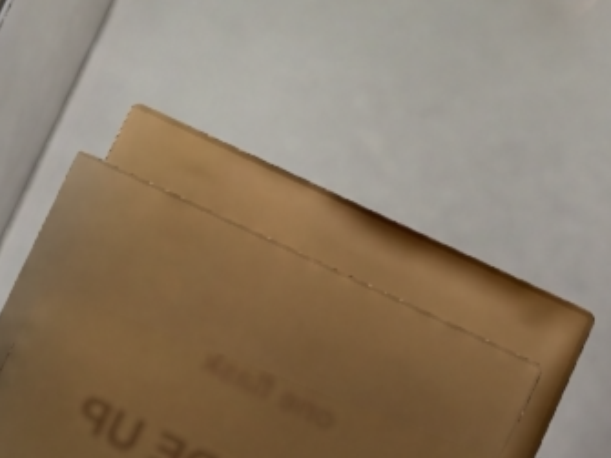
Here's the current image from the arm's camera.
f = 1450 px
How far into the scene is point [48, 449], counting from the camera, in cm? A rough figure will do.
17 cm.

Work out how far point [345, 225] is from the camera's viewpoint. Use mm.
177 mm.

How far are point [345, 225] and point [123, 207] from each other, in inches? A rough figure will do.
1 in.

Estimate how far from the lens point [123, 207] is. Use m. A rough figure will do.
0.18 m.

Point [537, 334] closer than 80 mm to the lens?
Nope.

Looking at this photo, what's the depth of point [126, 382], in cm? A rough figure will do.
17 cm.

